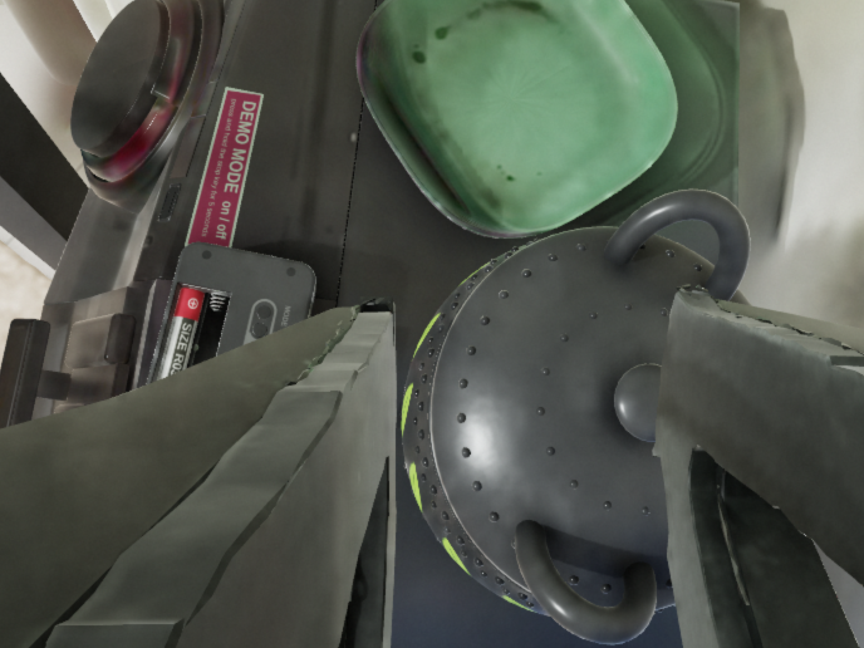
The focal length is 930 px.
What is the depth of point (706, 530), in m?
0.07
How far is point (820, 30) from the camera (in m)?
0.50
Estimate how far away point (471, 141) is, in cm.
44.0
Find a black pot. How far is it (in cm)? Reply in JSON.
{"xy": [438, 505], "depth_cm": 29.4}
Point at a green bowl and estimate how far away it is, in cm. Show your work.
Position in the image: (495, 104)
Opposite edges: (401, 161), (630, 9)
Apparent span = √((630 − 401)² + (161 − 9)²) = 275 px
Actual span ≈ 13.4 cm
Distance from the camera = focal length × actual span / apparent span = 930 × 13.4 / 275 = 45.3 cm
